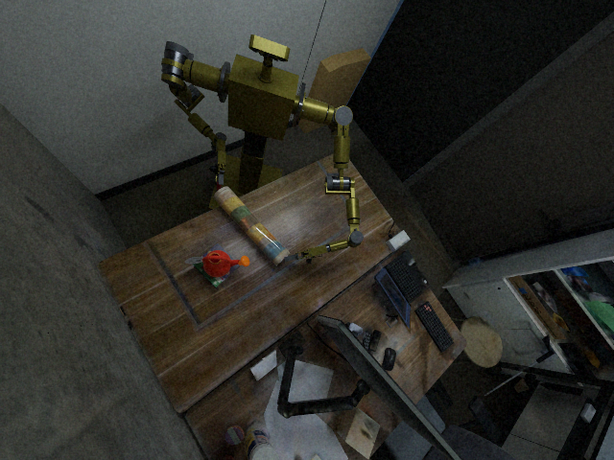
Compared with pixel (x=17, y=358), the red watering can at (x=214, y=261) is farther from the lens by 76cm.
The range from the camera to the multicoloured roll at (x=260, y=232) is 132cm.
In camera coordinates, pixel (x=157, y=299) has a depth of 119cm.
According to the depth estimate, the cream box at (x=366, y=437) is 119cm from the camera.
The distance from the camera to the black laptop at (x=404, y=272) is 163cm.
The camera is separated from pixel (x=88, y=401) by 61cm.
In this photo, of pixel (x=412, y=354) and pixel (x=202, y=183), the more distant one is pixel (x=202, y=183).
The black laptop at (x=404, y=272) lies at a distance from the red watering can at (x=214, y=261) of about 111cm.
